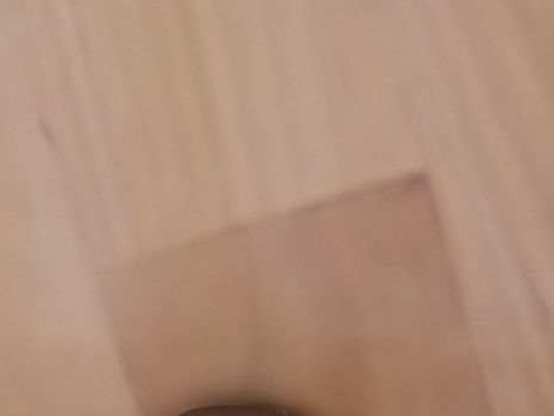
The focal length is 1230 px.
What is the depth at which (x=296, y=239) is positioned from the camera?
17.2 centimetres

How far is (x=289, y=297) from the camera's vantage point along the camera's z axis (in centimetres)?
17.2

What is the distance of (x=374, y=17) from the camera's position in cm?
17.1

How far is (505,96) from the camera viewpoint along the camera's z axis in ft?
0.567

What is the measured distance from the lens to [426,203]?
0.566 feet

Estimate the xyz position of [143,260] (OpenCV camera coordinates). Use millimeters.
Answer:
(-19, 7, 170)

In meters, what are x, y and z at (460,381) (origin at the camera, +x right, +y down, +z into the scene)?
(0.026, 0.024, 0.173)

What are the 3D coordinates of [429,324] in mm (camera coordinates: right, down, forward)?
(21, 16, 173)

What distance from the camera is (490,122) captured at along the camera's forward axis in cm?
17.3

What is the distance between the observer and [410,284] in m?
0.173

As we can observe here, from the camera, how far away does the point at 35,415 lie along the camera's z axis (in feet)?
0.558

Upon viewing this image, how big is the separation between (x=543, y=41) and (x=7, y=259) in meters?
0.080

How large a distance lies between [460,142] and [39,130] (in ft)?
0.191

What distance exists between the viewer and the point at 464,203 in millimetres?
173

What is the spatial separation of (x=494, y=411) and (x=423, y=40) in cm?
5.3
